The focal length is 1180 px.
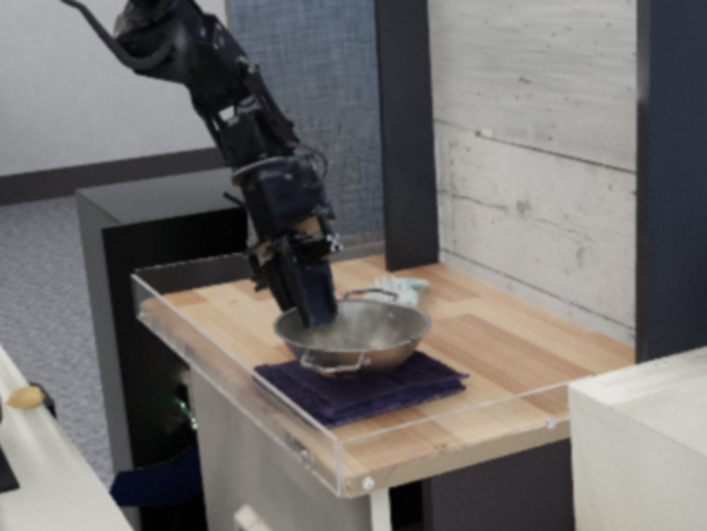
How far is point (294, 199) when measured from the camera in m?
0.779

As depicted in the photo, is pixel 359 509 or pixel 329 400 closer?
pixel 359 509

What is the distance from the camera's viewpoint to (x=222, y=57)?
0.763 meters

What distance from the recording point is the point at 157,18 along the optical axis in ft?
2.393

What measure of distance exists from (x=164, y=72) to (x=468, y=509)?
13.24 inches

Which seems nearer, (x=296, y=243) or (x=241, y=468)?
(x=296, y=243)

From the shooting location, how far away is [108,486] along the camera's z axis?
1.869 meters

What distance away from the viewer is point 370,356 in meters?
0.704

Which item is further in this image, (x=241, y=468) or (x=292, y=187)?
(x=241, y=468)

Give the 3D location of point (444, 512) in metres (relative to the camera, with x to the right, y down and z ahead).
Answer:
(0.052, 0.141, 0.669)

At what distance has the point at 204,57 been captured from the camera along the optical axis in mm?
758

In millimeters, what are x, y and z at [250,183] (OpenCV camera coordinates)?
(-67, -53, 778)

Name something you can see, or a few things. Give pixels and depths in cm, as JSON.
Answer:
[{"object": "wok", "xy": [359, 336], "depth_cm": 78.2}]

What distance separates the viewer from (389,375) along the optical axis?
0.749 metres

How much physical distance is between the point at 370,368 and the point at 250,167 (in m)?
0.157

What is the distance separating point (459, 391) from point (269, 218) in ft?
0.544

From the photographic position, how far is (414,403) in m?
0.718
